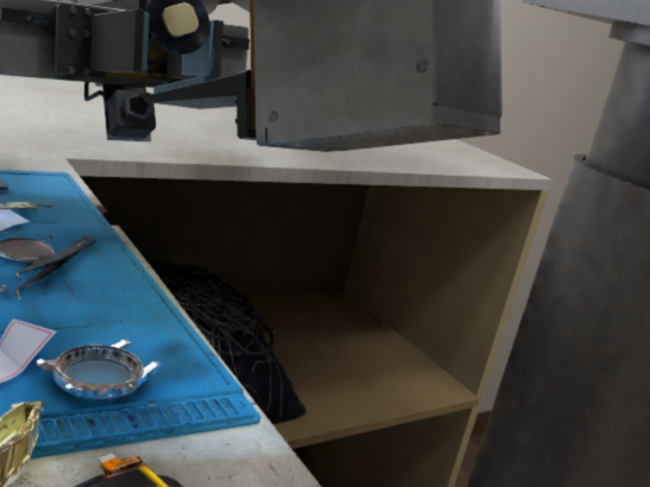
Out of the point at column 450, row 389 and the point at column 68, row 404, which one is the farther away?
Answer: point at column 450, row 389
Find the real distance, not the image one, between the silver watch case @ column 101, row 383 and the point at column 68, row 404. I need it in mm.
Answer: 21
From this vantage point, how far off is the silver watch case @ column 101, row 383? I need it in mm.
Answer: 374
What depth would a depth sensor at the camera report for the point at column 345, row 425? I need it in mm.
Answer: 1125
